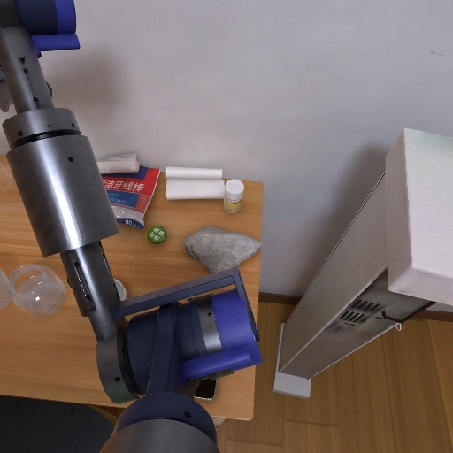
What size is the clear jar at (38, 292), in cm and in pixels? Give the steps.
True size ≈ 10.0 cm
Edge pixels: (15, 269), (57, 311)
Apparent size = √((57 - 15)² + (311 - 269)²) = 59 px
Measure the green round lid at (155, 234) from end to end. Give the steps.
True size ≈ 4.0 cm
Edge pixels: (146, 234), (167, 234)
Apparent size = 167 - 146 = 21 px
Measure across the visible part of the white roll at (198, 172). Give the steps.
True size ≈ 12.0 cm
Edge pixels: (165, 172), (222, 172)
Apparent size = 222 - 165 = 57 px
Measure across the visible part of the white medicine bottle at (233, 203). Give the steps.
True size ≈ 3.6 cm
Edge pixels: (223, 203), (241, 204)
Apparent size = √((241 - 223)² + (204 - 203)²) = 18 px
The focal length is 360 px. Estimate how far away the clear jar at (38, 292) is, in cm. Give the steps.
Distance from the camera = focal length · true size / apparent size = 360 · 10.0 / 59 = 61.0 cm
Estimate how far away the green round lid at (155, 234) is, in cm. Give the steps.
Distance from the camera = focal length · true size / apparent size = 360 · 4.0 / 21 = 68.6 cm
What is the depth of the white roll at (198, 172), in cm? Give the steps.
Distance from the camera = focal length · true size / apparent size = 360 · 12.0 / 57 = 75.8 cm
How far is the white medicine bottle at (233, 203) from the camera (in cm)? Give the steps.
Distance from the camera = focal length · true size / apparent size = 360 · 3.6 / 18 = 72.0 cm
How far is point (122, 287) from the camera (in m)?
0.63
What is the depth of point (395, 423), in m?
1.25
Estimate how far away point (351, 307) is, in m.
0.64
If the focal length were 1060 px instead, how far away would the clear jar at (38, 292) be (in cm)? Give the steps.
Distance from the camera = focal length · true size / apparent size = 1060 · 10.0 / 59 = 179.7 cm
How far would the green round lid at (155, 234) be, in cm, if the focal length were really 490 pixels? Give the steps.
Distance from the camera = focal length · true size / apparent size = 490 · 4.0 / 21 = 93.3 cm
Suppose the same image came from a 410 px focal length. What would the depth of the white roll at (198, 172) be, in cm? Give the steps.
Distance from the camera = focal length · true size / apparent size = 410 · 12.0 / 57 = 86.3 cm
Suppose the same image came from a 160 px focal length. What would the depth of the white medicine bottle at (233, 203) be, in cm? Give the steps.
Distance from the camera = focal length · true size / apparent size = 160 · 3.6 / 18 = 32.0 cm
